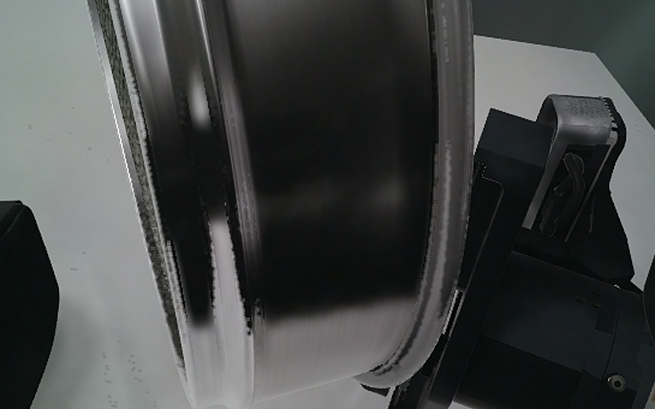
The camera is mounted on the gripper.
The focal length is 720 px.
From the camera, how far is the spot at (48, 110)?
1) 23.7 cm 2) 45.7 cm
2)
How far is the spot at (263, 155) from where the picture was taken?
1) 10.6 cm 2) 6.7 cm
1)
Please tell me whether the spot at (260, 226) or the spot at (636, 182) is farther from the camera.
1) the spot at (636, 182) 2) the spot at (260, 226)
1)
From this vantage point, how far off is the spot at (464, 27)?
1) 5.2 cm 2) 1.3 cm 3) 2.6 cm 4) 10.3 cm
4)
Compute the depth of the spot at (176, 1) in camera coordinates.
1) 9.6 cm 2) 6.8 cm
1)
